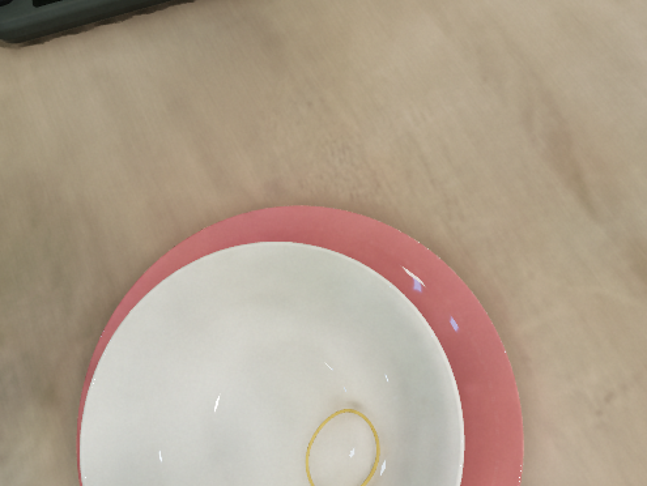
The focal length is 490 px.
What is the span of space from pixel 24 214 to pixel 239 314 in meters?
0.164

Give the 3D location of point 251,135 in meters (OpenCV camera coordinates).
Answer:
(-0.048, -0.071, 0.322)

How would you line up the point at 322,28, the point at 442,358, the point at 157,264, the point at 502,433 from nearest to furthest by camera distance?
the point at 442,358, the point at 502,433, the point at 157,264, the point at 322,28

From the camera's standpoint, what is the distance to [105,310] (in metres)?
0.284

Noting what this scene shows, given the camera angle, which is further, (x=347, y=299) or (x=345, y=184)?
(x=345, y=184)

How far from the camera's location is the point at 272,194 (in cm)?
30.7

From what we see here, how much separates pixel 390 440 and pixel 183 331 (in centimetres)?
11.7

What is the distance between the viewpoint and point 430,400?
0.727ft

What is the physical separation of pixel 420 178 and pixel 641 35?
18.7 cm

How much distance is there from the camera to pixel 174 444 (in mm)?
241

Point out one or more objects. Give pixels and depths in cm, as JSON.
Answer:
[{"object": "white dish", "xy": [229, 333], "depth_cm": 26.0}]

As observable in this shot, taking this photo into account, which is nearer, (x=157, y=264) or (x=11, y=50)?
(x=157, y=264)

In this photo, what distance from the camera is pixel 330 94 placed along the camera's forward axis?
1.086 ft

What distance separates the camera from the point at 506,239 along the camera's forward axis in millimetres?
294

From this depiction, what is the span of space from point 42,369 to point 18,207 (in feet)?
0.353

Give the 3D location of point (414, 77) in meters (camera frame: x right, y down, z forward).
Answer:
(0.061, -0.112, 0.334)

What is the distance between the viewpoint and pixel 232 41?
0.348 m

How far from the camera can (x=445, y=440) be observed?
8.24 inches
